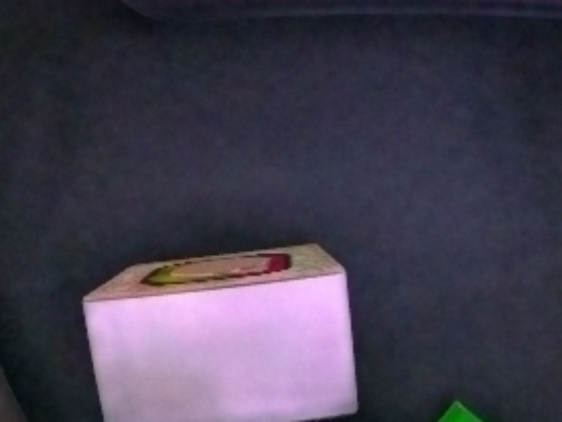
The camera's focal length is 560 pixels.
Prompt: what is distance of the small white block seen at <228, 368> to the camera
1. 13.5 cm 2. 7.5 cm 3. 2.3 cm 4. 4.2 cm
Response: 2.

Prompt: I want to know how far point <443, 360> is from the camera.
1. 5.4 cm 2. 11.5 cm
Response: 2.

Prompt: What depth does the camera see point <157, 203> at?
1. 11.0 cm 2. 18.9 cm
Response: 1.

Prompt: Point <394, 412> — depth?
1. 11.5 cm 2. 5.3 cm
Response: 1.

Prompt: How distant is point <394, 412> from the small white block seen at <228, 368>?
1. 1.3 cm 2. 0.6 cm 3. 5.6 cm 4. 2.7 cm
Response: 3.

Prompt: Based on this photo, what's the distance between point <27, 212> and point <443, 360>?
1. 2.4 cm 2. 9.4 cm 3. 6.0 cm 4. 3.8 cm
Response: 2.

Prompt: Next, the distance between point <329, 240> and point <485, 205>.
1. 2.4 cm 2. 3.4 cm
Response: 2.

